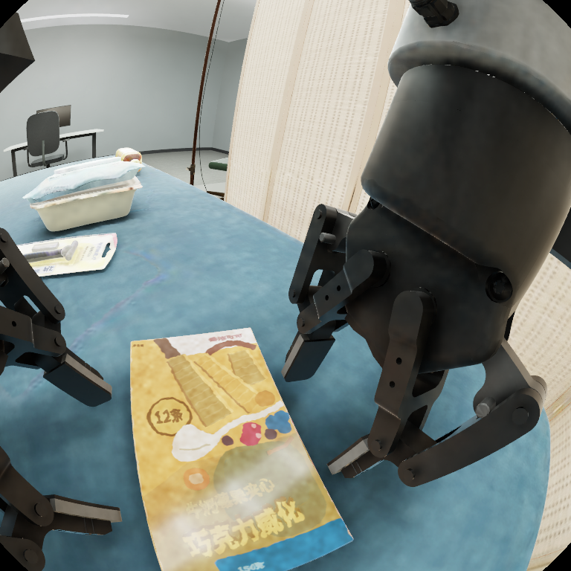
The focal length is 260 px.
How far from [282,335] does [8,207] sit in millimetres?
680

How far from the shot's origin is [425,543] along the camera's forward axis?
0.09 metres

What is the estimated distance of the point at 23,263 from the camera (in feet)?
0.28

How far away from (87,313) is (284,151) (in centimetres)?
107.5

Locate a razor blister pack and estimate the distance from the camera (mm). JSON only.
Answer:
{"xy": [58, 253], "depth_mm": 231}

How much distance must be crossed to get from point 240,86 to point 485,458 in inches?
66.93

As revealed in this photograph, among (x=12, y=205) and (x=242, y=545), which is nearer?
(x=242, y=545)

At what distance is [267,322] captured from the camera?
0.24 meters

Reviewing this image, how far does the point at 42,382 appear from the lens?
0.419 ft

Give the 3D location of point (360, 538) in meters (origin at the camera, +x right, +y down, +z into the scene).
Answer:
(0.043, 0.143, 0.096)

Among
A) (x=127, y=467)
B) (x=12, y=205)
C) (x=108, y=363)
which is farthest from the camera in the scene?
(x=12, y=205)

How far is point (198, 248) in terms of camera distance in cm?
32.1

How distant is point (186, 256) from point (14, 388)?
0.774 feet

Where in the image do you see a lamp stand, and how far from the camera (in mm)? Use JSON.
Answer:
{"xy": [193, 165], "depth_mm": 1187}

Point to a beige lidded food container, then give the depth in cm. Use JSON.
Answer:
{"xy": [103, 209], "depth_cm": 32.7}

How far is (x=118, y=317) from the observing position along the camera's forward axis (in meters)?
0.20

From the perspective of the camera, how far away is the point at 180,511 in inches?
3.15

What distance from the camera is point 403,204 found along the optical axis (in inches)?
2.42

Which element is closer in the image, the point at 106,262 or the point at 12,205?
the point at 106,262

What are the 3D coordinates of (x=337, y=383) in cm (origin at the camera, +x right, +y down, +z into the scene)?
(4.0, 7.5, 19.2)

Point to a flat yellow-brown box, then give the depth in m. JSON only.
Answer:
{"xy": [237, 475], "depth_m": 0.102}
